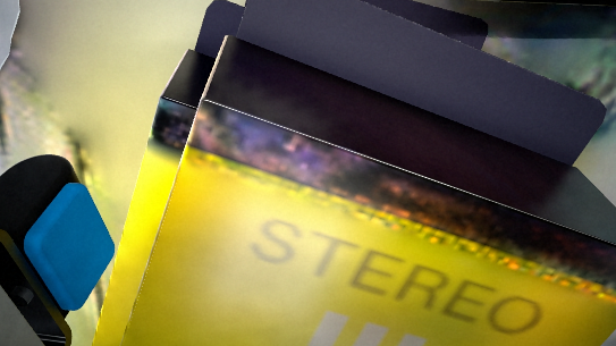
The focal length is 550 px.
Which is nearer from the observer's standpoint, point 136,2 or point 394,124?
point 394,124

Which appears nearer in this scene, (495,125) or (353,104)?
(353,104)

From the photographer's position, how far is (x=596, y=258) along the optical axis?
14.3cm

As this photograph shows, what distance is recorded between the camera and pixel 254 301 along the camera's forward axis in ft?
0.48

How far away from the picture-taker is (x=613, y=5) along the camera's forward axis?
0.23m

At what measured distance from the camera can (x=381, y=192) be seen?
131mm

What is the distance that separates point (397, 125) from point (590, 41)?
0.19 metres

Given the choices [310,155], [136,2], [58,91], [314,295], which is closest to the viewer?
[310,155]

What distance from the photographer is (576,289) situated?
148 millimetres

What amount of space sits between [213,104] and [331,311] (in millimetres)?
66

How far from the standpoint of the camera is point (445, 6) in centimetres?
27.7

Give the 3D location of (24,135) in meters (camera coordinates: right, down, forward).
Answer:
(-0.158, -0.021, 0.303)

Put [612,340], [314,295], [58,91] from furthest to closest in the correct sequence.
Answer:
[612,340], [58,91], [314,295]

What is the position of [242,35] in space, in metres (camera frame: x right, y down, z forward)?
(-0.020, -0.042, 0.167)

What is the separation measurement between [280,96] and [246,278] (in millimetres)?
48

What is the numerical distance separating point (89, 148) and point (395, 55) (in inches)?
8.08

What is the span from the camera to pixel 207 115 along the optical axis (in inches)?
4.74

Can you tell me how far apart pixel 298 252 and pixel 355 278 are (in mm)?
17

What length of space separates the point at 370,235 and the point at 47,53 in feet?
0.73

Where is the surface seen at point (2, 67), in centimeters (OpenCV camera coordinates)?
(-16.0, -5.5, 28.4)

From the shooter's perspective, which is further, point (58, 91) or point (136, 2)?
point (58, 91)

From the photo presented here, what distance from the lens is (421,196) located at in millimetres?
132

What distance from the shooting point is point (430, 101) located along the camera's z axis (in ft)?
0.59
